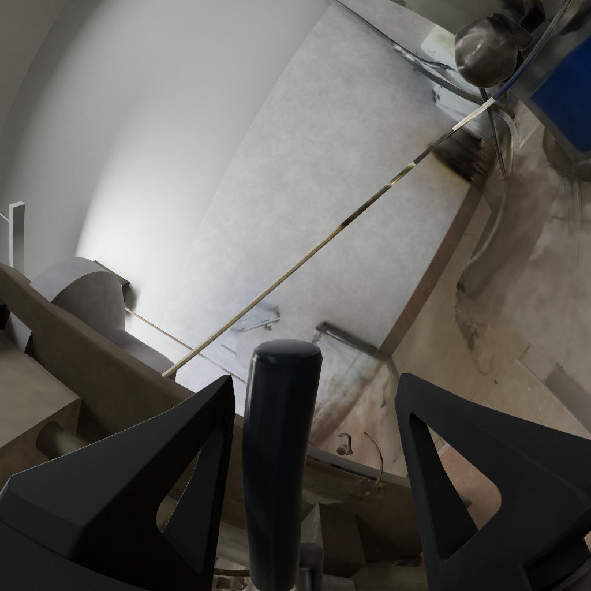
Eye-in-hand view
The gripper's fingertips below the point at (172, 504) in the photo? no
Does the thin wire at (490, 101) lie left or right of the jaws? right
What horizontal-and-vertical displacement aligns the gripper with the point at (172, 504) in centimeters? 13.8 to the left, 23.1 down
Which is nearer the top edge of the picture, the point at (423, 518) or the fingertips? the fingertips
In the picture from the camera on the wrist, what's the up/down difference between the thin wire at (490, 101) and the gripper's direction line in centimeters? 19.3 up
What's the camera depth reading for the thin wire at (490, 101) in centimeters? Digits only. 26.4
